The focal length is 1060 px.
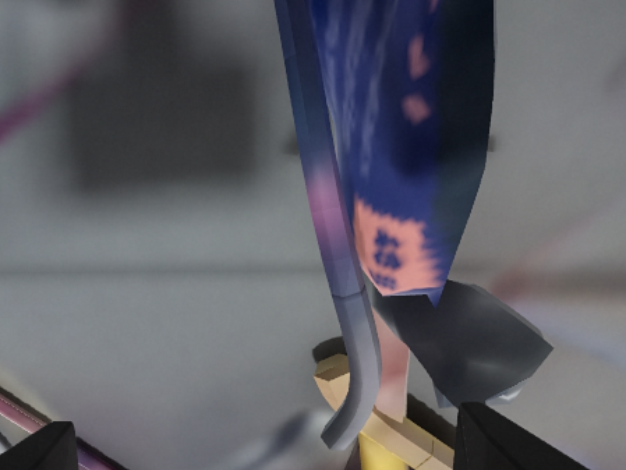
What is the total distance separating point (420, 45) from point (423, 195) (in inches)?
1.01

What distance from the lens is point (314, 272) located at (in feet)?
0.798

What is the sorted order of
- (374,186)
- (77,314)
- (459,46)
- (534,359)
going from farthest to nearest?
(77,314) > (534,359) > (374,186) > (459,46)

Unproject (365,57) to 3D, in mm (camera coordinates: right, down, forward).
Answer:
(8, -28, 169)

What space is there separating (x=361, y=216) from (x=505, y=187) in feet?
0.223

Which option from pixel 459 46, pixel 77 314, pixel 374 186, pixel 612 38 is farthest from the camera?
pixel 77 314

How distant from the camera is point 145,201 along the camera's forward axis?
22.4cm

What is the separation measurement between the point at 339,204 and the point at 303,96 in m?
0.017

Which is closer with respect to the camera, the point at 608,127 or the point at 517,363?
the point at 517,363

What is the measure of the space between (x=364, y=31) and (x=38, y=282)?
0.339 ft

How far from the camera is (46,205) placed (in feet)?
0.725

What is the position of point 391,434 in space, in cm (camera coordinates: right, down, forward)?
(1.9, 4.9, 26.0)

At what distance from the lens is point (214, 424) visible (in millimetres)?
268

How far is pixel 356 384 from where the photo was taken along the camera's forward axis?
0.558 ft

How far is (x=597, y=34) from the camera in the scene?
217 mm

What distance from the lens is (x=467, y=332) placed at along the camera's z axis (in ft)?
0.634

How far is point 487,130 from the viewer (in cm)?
15.9

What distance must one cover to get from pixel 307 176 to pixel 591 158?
100 mm

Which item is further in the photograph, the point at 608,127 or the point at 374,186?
the point at 608,127

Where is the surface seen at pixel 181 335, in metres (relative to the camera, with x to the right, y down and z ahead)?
(-0.031, 0.024, 0.248)

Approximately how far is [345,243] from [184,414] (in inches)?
4.75

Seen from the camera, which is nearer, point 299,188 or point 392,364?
point 299,188

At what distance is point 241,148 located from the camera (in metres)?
0.220
